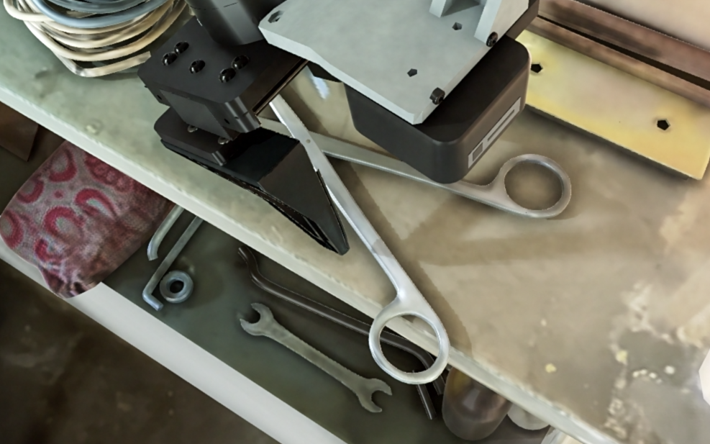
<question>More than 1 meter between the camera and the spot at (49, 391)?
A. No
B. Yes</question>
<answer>B. Yes</answer>
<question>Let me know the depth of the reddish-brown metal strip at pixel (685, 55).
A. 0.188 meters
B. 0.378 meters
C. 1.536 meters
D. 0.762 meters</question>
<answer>B. 0.378 meters</answer>
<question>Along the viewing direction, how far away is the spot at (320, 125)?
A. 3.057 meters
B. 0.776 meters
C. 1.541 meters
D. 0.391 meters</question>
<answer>D. 0.391 meters</answer>
